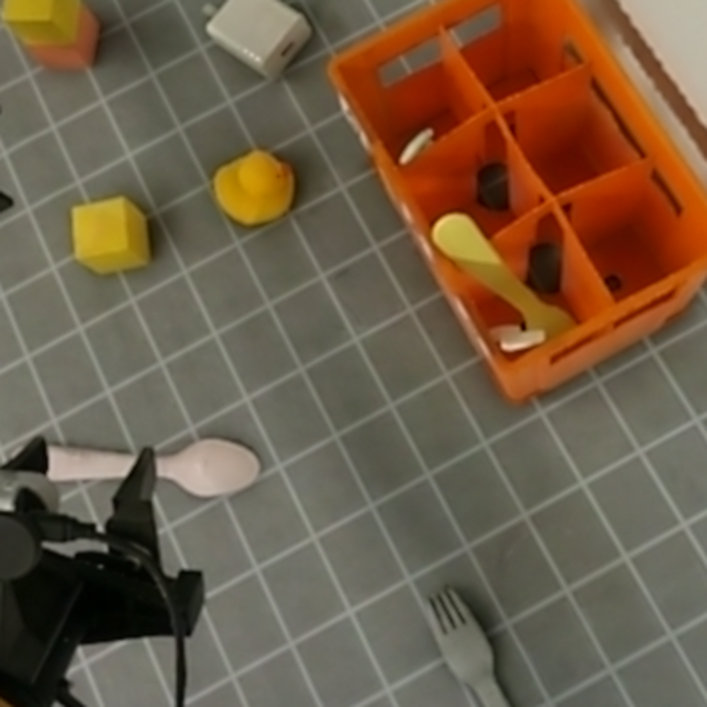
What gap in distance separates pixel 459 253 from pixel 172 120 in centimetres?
27.5

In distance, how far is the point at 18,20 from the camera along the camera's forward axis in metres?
0.644

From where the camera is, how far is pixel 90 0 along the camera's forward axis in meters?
0.718

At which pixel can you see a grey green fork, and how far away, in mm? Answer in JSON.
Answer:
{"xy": [467, 648], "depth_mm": 580}

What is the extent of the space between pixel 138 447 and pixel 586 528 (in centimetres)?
27.9

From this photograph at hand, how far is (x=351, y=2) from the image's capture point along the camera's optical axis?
27.02 inches

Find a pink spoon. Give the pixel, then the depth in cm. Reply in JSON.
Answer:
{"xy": [230, 471], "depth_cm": 62.5}

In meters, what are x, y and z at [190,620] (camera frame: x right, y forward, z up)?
(-0.067, 0.432, -0.109)

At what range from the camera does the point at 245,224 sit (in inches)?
26.18

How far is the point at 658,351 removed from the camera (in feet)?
1.996

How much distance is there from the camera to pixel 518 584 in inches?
23.44

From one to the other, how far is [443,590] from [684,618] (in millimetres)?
137

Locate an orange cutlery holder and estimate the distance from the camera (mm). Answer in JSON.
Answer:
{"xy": [606, 178], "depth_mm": 514}

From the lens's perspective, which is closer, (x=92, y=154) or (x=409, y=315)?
(x=409, y=315)

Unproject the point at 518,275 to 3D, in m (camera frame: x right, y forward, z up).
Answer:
(0.100, 0.608, 0.048)

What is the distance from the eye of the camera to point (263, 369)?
0.644m

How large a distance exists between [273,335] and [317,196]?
0.097m

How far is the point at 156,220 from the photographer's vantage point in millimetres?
676
